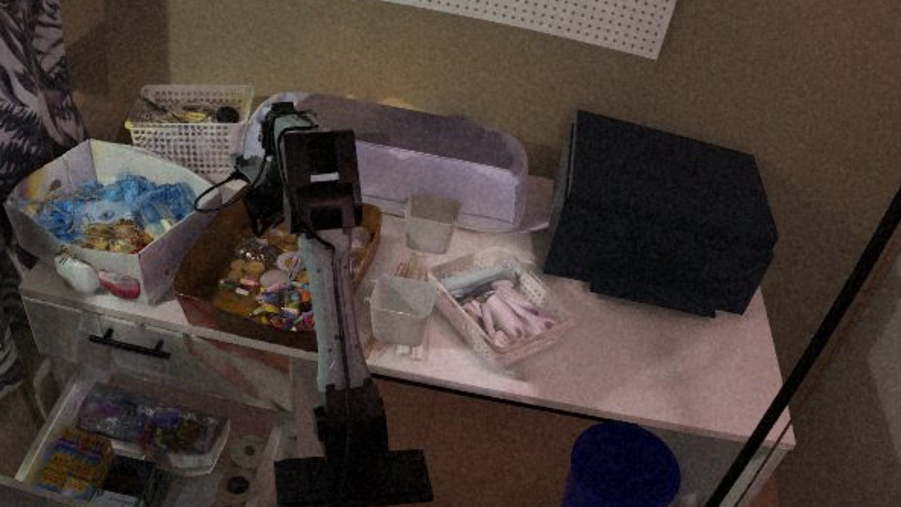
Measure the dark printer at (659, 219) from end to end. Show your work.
Actual span: about 42.7 cm
Edge pixels: (552, 192), (772, 249)
Span in pixels = sqrt((772 - 552)^2 + (249 - 192)^2) = 227 px
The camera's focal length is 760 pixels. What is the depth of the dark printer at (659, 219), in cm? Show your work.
Distance from the camera = focal length * actual span / span in pixels = 760 * 42.7 / 227 = 143.0 cm
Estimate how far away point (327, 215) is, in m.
0.895
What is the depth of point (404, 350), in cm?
117.9
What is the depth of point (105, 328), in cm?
112.4
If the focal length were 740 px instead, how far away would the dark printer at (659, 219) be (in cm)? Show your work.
Distance from the camera = focal length * actual span / span in pixels = 740 * 42.7 / 227 = 139.2 cm
